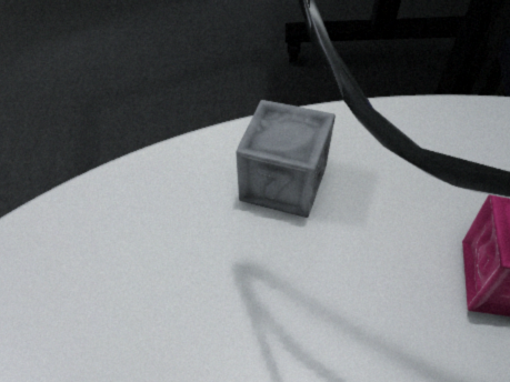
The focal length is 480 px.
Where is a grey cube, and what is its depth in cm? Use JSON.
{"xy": [297, 152], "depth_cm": 31.7}
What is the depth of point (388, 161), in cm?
37.1
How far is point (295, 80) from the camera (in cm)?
153.2
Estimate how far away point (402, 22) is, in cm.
145.2
